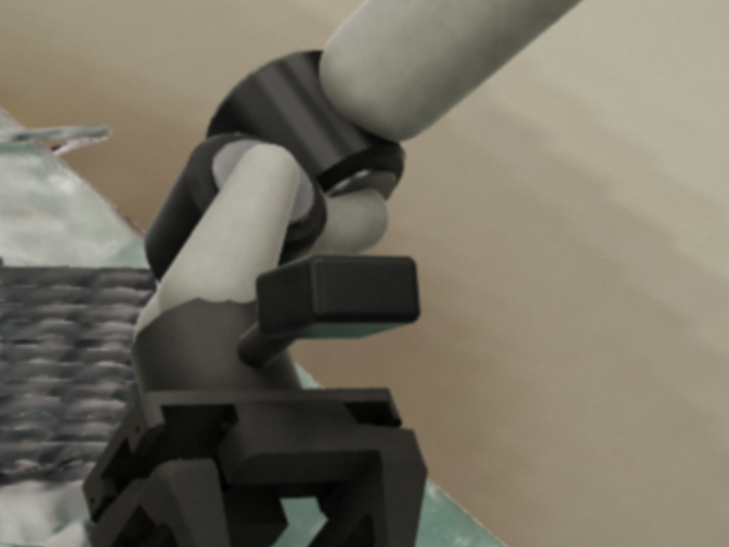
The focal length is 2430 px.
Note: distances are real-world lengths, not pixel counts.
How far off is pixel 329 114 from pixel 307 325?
0.179m

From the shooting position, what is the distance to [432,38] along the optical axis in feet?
3.066

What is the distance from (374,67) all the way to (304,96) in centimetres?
3.3

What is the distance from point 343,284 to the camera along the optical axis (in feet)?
2.599

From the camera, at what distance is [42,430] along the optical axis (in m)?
1.038

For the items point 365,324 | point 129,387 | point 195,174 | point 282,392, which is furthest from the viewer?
point 129,387

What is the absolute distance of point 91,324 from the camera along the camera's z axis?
3.573 feet

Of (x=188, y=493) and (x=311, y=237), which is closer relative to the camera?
(x=188, y=493)

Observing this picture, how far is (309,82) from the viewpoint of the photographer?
0.962 meters

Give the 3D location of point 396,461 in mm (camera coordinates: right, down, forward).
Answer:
(11, 66, 854)

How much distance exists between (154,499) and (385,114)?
0.680 feet

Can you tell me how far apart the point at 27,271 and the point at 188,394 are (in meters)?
0.311

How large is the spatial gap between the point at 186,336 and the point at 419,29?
159 millimetres

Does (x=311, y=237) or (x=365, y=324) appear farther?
(x=311, y=237)

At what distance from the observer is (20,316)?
1.106 meters

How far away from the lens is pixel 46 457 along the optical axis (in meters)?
1.026

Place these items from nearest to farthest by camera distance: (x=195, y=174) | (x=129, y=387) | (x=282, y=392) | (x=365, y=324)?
(x=365, y=324), (x=282, y=392), (x=195, y=174), (x=129, y=387)

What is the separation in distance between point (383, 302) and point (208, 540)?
9.9 centimetres

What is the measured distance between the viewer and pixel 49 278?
1.129 meters

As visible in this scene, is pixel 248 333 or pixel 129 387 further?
pixel 129 387

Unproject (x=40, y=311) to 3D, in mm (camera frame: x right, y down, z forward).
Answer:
(-147, 17, 1103)

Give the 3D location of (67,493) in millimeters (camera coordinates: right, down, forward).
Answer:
(-123, 91, 1004)

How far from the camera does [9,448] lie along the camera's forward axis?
102.4cm
